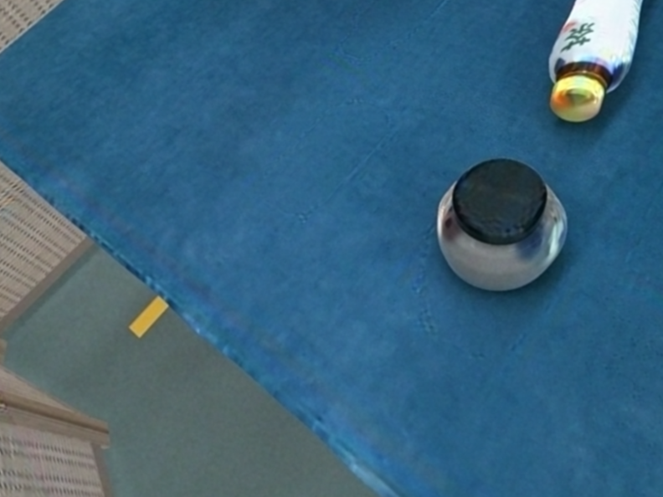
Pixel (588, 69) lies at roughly 46.2cm from the camera.
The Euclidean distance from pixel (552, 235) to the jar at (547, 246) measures 0.9cm.
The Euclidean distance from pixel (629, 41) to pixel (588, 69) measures 4.3cm.
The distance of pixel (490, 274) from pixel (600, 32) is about 24.3cm.
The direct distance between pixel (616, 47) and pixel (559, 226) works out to 18.3cm.
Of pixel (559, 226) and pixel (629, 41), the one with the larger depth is pixel (629, 41).
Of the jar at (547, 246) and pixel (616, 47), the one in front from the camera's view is the jar at (547, 246).
